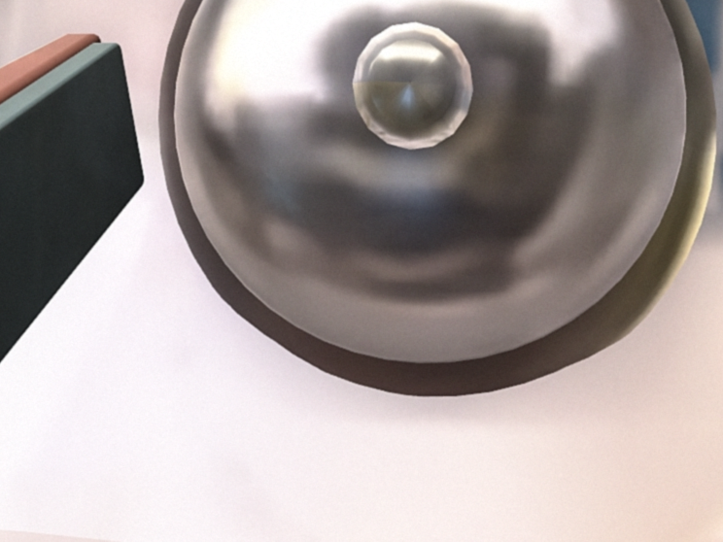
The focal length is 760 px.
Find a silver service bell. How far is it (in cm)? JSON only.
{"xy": [462, 170], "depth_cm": 8.5}
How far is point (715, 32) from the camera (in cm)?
11.9
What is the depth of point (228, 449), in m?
0.12
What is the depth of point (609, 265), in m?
0.10
